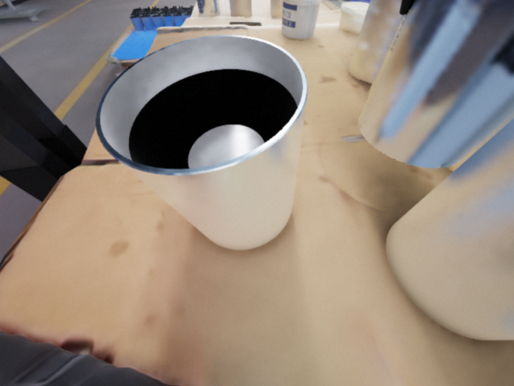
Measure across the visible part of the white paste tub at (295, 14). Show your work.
True size: about 7.2 cm
Edge pixels: (282, 12), (317, 12)
Apparent size = 317 - 282 = 35 px
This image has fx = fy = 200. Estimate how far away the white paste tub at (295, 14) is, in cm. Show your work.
Depth = focal length * true size / apparent size = 200 * 7.2 / 35 = 41.1 cm
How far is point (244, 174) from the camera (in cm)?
6.8
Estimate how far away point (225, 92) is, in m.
0.131
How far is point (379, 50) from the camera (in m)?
0.290
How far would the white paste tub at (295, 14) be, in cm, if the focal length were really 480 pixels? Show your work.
Depth = focal length * true size / apparent size = 480 * 7.2 / 35 = 98.7 cm
